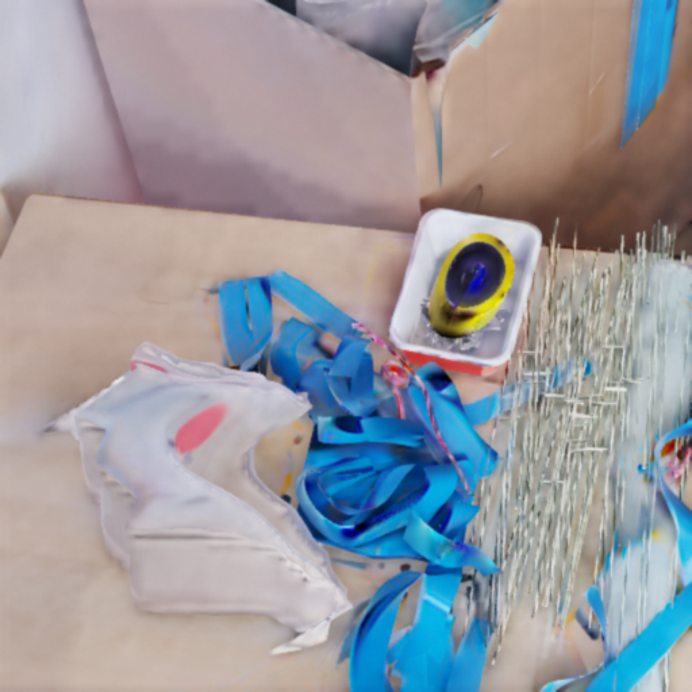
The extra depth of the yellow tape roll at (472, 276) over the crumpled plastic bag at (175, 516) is 0.24 m.
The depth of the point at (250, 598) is 1.15 m.
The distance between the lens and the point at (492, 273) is 1.32 m.
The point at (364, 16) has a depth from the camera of 1.30 m.
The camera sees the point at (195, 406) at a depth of 1.13 m.
